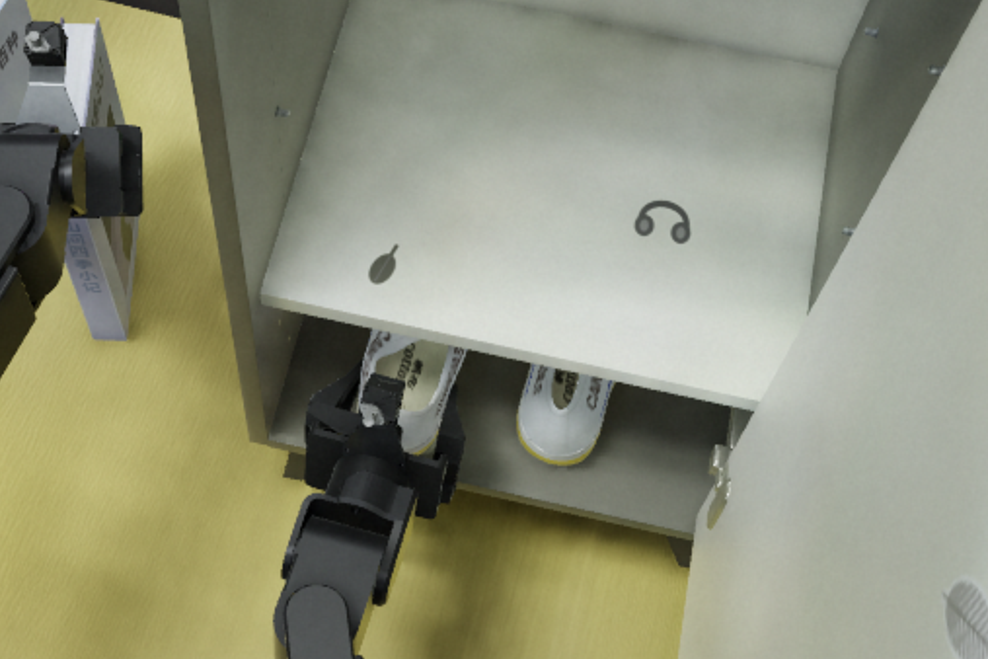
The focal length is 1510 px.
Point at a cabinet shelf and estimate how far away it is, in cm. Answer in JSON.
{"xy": [700, 207], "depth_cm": 106.9}
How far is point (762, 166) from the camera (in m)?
1.087
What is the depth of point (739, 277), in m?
1.046
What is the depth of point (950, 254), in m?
0.608
